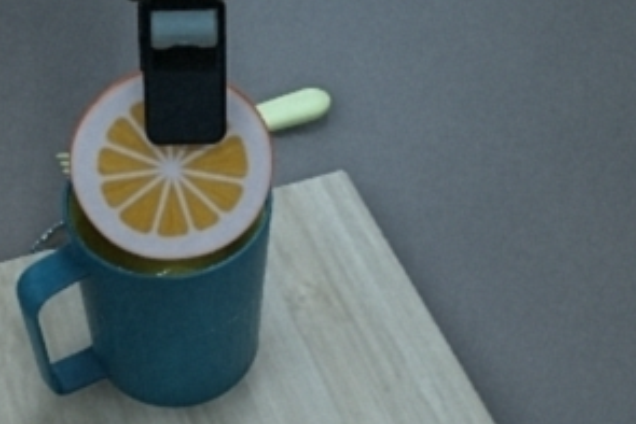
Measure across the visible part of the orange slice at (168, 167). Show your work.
True span ≈ 5.7 cm
Opposite edges: (69, 153), (271, 183)
Span in pixels = √((271 − 69)² + (183 − 153)²) = 204 px
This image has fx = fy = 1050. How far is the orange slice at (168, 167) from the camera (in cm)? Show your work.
Depth = focal length × true span / span in pixels = 1050 × 5.7 / 204 = 29.3 cm
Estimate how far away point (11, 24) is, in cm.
65.4
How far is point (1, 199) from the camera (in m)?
0.567
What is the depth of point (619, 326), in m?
0.500
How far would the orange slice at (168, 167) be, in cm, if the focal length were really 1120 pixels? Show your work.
Depth = focal length × true span / span in pixels = 1120 × 5.7 / 204 = 31.3 cm
